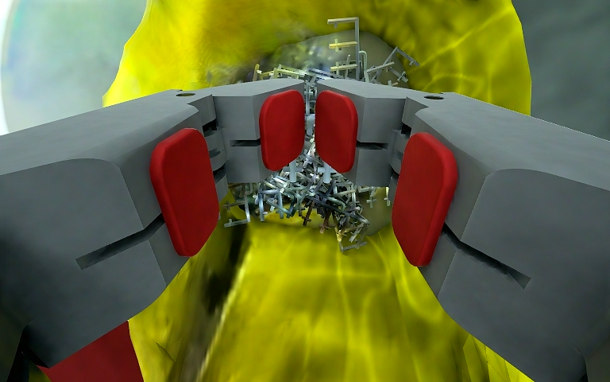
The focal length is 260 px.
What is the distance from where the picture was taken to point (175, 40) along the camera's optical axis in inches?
9.16

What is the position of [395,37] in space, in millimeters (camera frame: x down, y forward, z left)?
(-190, 321, -112)

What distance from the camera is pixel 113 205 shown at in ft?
0.153

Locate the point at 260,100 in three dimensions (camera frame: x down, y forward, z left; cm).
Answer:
(-3.3, 9.4, 1.6)

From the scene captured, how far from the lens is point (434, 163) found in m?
0.053

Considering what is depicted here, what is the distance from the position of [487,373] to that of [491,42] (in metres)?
0.240

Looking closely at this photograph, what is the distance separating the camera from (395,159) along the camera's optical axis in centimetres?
9.1

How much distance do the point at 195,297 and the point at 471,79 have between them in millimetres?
316

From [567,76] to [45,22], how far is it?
3.707 ft

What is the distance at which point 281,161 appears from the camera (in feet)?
0.368

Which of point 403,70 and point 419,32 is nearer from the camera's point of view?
point 419,32

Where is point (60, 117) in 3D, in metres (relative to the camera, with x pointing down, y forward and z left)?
(-0.099, 0.350, 0.330)

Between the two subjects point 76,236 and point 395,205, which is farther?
point 395,205

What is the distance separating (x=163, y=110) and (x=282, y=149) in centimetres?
5.1

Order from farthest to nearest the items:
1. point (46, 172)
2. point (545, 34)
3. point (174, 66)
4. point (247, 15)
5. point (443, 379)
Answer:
point (545, 34), point (247, 15), point (174, 66), point (443, 379), point (46, 172)

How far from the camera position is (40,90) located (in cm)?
32.8

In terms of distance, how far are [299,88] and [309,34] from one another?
272mm

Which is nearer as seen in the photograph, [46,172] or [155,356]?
[46,172]

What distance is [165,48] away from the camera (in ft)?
0.740

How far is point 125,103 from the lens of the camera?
0.237 feet

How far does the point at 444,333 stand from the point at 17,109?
0.495 metres

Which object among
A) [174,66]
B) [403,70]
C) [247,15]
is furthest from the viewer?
[403,70]

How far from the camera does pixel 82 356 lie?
37.1cm
